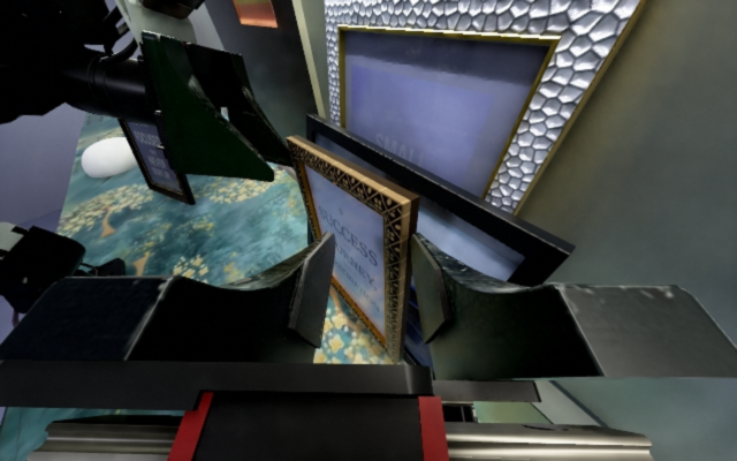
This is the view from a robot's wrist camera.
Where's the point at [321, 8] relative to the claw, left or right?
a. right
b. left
b. left
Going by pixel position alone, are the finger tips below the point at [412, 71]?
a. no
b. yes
b. yes
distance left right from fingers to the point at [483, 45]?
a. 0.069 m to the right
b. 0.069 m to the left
a. 0.069 m to the right
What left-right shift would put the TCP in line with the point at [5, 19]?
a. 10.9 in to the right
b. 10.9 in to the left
b. 10.9 in to the left
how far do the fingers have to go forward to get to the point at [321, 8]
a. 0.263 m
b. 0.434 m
a. 0.263 m
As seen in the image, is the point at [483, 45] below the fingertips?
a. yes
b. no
b. no
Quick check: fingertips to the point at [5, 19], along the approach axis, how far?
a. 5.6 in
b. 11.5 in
a. 5.6 in
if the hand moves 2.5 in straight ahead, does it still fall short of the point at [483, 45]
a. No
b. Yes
b. Yes
